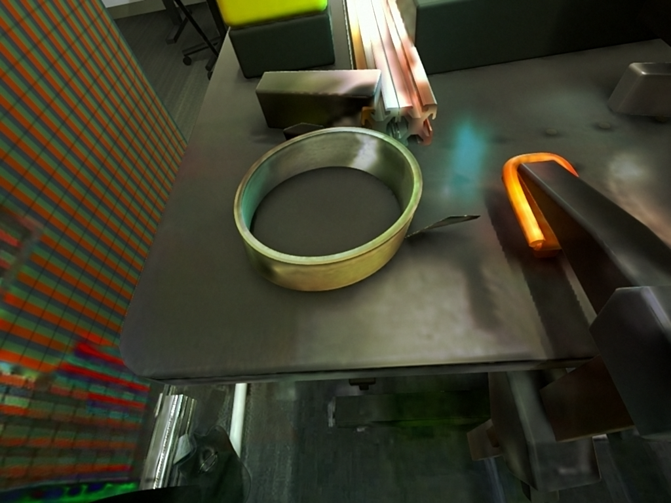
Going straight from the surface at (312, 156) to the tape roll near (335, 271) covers 3.1 inches.
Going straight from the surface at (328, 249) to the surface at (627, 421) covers 4.5 inches.
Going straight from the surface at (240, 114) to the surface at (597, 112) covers 8.5 inches.
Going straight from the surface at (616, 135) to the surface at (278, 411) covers 37.2 inches.
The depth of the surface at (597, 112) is 6.9 inches.
